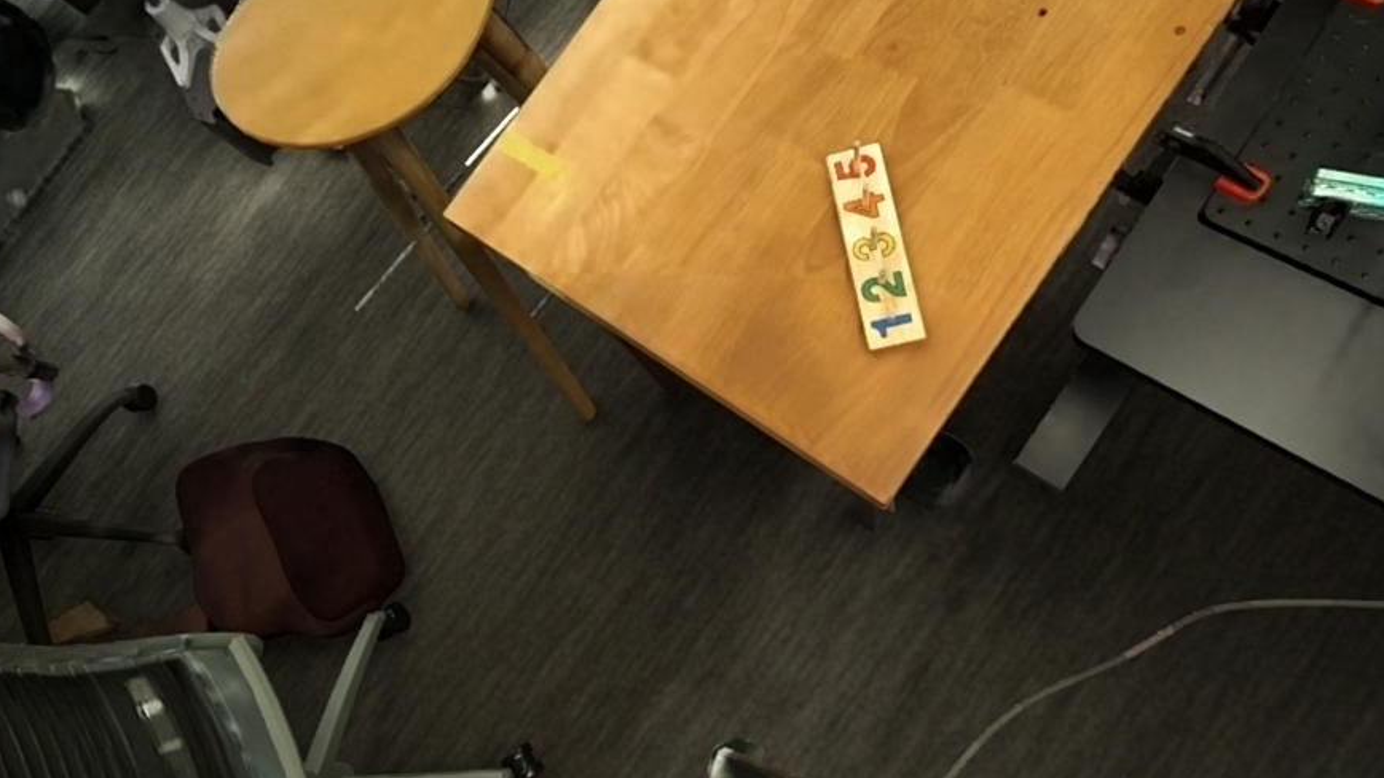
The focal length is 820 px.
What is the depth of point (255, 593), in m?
1.626
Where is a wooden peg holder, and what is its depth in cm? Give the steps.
Position in the image: (893, 282)
Edge pixels: (852, 149), (897, 347)
Apparent size = √((897 − 852)² + (347 − 149)²) = 203 px
Real size ≈ 20.1 cm
Depth = focal length × real size / apparent size = 820 × 20.1 / 203 = 81.2 cm
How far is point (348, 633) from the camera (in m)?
1.653
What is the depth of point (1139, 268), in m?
0.775
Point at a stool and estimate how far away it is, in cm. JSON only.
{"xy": [383, 15], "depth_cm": 99.5}
